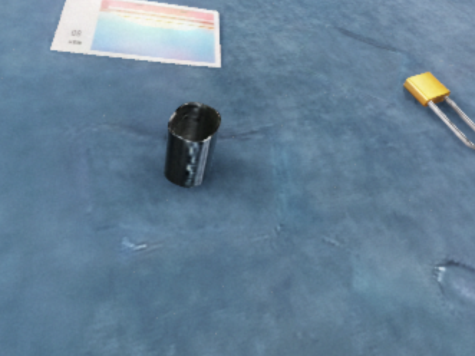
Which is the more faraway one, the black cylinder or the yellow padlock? the yellow padlock
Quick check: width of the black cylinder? 3.4 cm
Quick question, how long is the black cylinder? 6.1 cm
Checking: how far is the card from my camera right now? 46.9 cm
